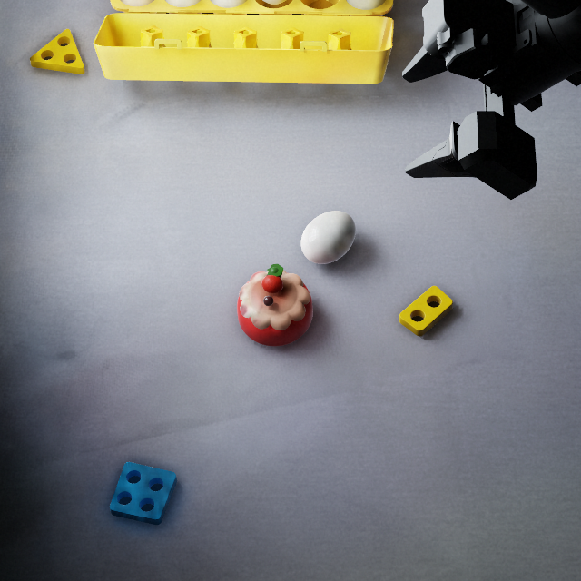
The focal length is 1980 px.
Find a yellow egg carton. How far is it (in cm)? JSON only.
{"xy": [236, 40], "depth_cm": 181.6}
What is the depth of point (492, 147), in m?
1.37
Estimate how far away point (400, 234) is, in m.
1.75
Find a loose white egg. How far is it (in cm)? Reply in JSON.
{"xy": [320, 241], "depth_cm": 170.3}
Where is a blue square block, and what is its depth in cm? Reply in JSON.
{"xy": [158, 511], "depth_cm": 159.8}
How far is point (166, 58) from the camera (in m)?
1.79
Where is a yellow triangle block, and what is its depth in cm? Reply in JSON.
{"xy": [60, 64], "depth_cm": 185.9}
